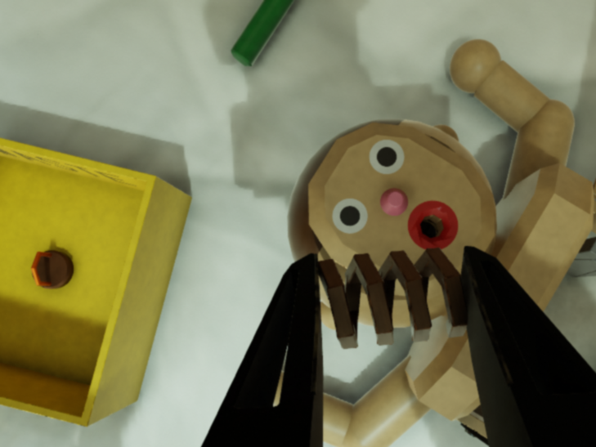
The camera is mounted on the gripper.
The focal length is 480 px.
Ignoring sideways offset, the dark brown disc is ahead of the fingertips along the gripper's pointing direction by 0.13 meters.
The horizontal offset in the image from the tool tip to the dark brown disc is 0.18 meters to the left.
